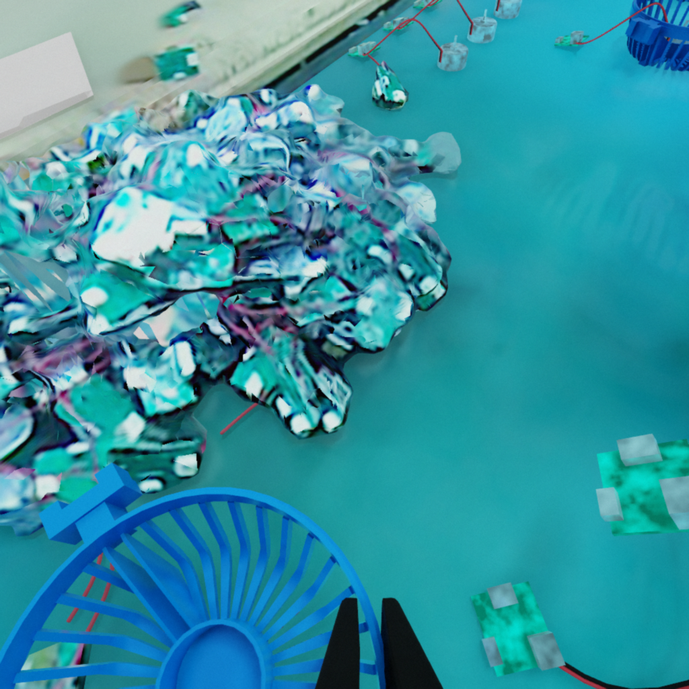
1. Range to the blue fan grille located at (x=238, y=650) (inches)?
Approximately 4.5in.
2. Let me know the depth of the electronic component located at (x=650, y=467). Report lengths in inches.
Approximately 4.0in.
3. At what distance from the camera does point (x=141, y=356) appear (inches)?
Approximately 6.7in.
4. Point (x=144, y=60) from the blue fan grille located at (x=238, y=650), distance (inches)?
Approximately 15.1in.
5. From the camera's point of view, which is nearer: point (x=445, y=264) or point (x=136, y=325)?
Point (x=136, y=325).
